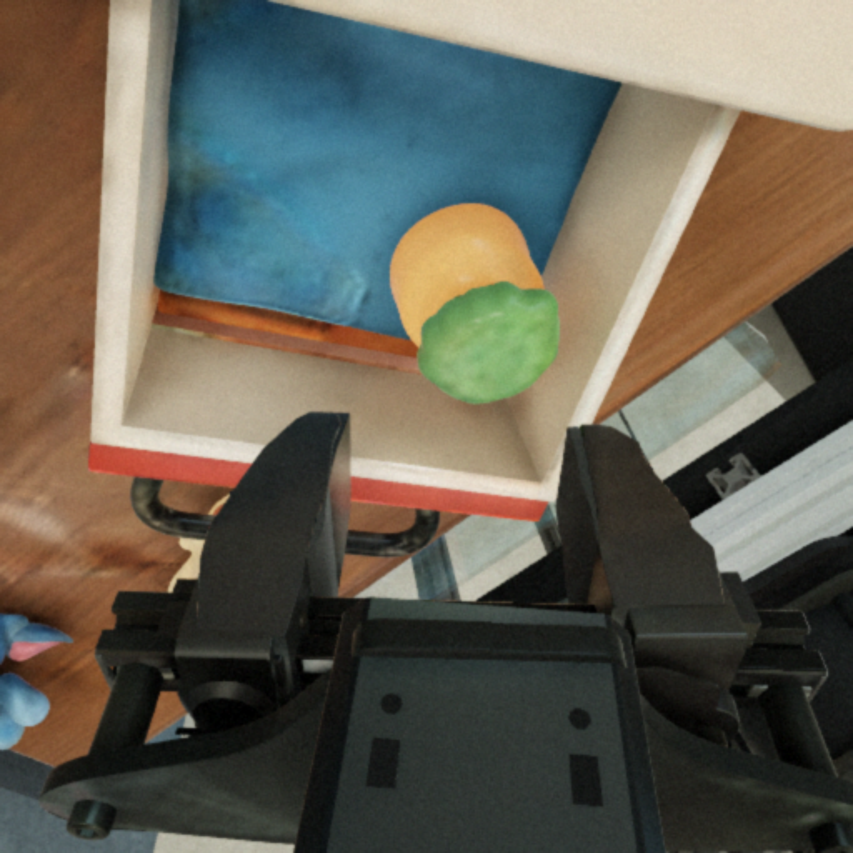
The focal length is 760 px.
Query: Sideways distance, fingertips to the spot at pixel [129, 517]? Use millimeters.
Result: Left 116 millimeters.
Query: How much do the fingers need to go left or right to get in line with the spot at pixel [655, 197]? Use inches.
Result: Right 1.7 inches.
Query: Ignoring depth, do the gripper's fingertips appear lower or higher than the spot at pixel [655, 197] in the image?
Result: Lower.
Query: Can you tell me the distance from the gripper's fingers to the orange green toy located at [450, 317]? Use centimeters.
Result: Approx. 3.7 centimeters.
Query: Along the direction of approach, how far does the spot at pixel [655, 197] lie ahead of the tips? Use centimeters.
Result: Approx. 4.4 centimeters.
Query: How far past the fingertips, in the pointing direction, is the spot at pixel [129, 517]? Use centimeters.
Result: Approx. 9.4 centimeters.
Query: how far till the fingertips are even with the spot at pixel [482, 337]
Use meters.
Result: Approx. 0.032 meters.
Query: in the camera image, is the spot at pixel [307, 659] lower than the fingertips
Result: Yes.
